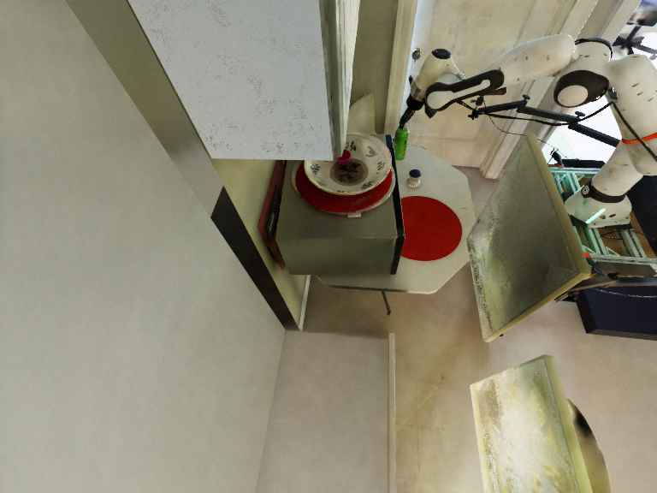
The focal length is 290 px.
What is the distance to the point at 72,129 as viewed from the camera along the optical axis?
1.558 feet

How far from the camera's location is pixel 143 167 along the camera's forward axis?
62.9 centimetres

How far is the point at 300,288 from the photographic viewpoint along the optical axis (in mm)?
1839

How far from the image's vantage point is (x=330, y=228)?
1.034 meters

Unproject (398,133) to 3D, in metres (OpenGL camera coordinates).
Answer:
(0.331, 0.534, -1.397)

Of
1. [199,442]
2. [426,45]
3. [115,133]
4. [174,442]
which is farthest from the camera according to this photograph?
[426,45]

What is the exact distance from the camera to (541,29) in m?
1.670

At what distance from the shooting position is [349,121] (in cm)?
180.7

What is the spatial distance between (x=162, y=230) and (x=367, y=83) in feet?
5.667

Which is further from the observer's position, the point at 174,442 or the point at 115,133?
the point at 174,442

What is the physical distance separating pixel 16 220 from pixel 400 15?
1.866 meters

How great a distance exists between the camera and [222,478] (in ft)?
3.598

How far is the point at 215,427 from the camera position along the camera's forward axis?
101.5cm

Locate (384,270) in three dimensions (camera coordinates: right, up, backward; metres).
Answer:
(0.228, -0.096, -1.197)

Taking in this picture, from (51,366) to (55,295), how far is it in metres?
0.112

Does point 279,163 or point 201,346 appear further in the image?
point 279,163

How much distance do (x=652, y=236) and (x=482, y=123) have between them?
1.391 m
